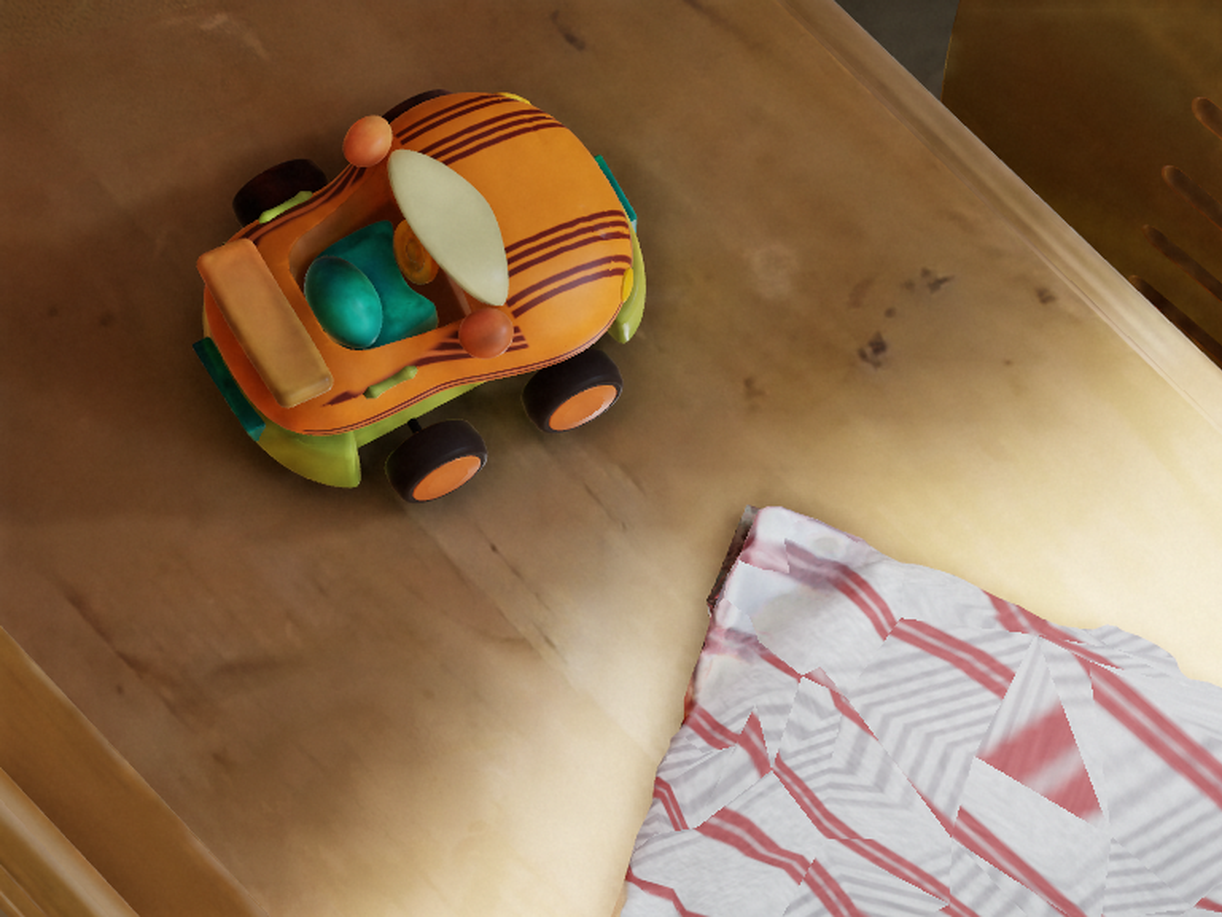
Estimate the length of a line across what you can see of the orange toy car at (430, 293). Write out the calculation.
Physical span ~ 12.1 cm
Endpoints: (227, 402), (621, 192)
Span in the image = sqrt((621 - 227)**2 + (402 - 192)**2) = 446 px
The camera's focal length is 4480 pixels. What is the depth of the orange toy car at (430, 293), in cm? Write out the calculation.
Depth = focal length * physical span / span in the image = 4480 * 12.1 / 446 = 121.5 cm
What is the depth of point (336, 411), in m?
1.189
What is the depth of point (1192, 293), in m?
1.452
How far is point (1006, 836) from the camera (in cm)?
118.4
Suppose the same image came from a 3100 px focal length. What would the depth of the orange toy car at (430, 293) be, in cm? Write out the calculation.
Depth = focal length * physical span / span in the image = 3100 * 12.1 / 446 = 84.1 cm
